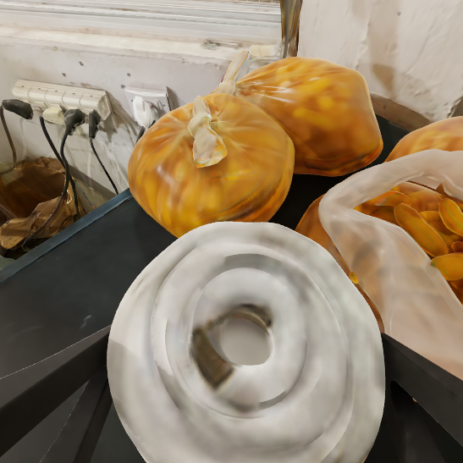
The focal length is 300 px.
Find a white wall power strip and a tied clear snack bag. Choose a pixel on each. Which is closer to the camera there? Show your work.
White wall power strip: pixel (55, 96), depth ≈ 65.9 cm
Tied clear snack bag: pixel (316, 96), depth ≈ 28.8 cm
Depths: 28.8 < 65.9
Closer: tied clear snack bag
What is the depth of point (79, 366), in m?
0.082
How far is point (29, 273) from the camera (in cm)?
29.2
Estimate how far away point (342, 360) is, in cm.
8.9
